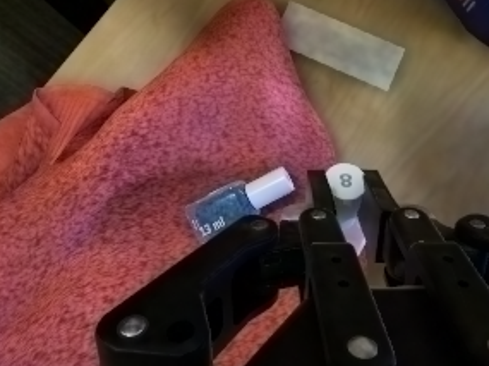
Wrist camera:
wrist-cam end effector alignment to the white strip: Right 23 mm; up 38 mm.
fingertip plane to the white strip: 157 mm.
